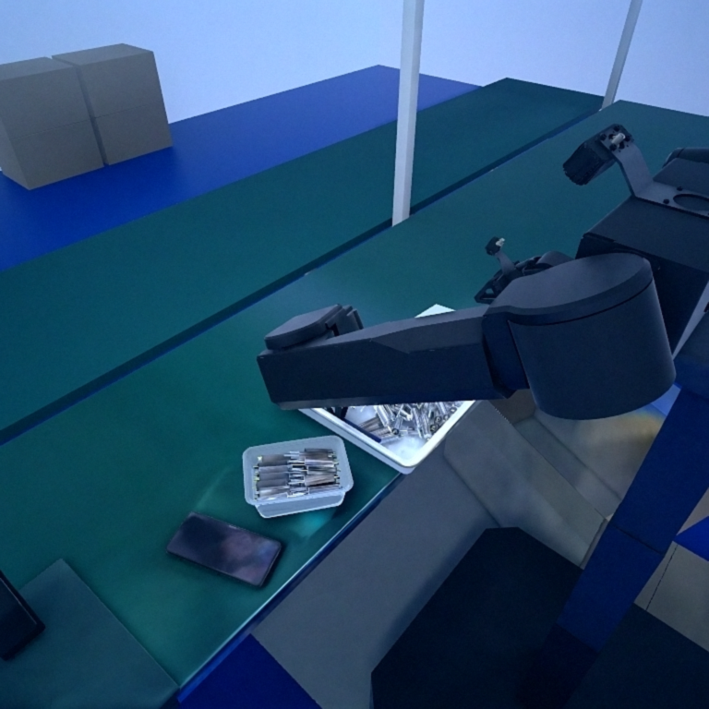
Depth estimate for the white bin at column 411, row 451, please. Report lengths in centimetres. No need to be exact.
105
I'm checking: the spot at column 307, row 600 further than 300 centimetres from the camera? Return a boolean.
false
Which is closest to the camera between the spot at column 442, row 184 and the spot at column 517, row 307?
spot at column 517, row 307
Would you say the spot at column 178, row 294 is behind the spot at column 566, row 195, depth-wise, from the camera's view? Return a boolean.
false
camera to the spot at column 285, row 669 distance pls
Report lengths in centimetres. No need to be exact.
145
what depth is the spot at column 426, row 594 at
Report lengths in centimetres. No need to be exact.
160
